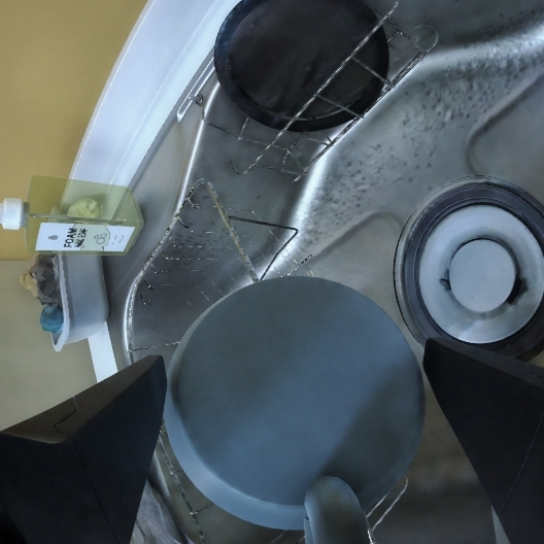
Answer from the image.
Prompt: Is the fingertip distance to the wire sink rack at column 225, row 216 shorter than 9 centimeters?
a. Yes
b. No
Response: b

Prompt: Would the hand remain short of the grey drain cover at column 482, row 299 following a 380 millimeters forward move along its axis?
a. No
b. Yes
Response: a

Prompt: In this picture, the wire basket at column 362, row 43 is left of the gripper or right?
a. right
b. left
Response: a

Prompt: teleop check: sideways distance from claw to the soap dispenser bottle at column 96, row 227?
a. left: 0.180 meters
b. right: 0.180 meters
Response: a

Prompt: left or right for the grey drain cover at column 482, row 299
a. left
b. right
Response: b

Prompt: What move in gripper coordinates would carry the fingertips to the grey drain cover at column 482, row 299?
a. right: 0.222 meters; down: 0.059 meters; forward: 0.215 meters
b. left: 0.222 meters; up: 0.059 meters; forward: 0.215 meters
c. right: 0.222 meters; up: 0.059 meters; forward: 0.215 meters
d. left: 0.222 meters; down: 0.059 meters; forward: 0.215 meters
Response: a

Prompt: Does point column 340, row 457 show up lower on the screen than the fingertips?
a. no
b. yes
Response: b

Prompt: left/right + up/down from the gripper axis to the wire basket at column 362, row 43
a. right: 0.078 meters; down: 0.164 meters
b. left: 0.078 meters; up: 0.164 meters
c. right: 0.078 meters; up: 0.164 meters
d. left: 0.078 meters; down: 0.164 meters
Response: c

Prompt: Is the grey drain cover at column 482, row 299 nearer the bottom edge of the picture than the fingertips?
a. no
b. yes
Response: a

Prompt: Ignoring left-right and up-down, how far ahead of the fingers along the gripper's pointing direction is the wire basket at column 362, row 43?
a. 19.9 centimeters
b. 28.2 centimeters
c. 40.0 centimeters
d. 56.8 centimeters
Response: a

